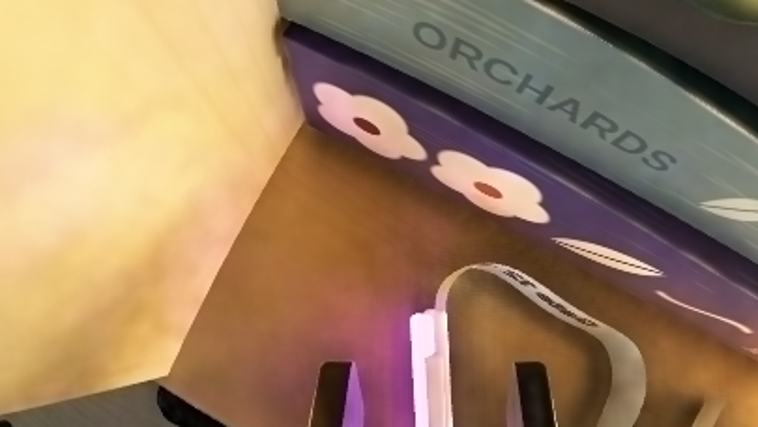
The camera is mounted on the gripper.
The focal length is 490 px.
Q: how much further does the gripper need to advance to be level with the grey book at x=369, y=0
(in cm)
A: 0.8 cm
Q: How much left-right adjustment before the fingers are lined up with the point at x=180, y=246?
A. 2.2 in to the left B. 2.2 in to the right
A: A
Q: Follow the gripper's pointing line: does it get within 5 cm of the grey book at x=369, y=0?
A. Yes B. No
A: B
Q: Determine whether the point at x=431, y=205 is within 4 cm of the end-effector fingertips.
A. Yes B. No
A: B
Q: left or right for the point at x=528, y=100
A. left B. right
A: B
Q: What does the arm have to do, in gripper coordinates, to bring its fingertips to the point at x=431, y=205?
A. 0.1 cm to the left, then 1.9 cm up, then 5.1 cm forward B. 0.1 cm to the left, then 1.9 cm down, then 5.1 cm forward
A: A
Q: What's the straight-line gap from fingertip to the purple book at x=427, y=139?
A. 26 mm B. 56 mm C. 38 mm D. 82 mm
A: B
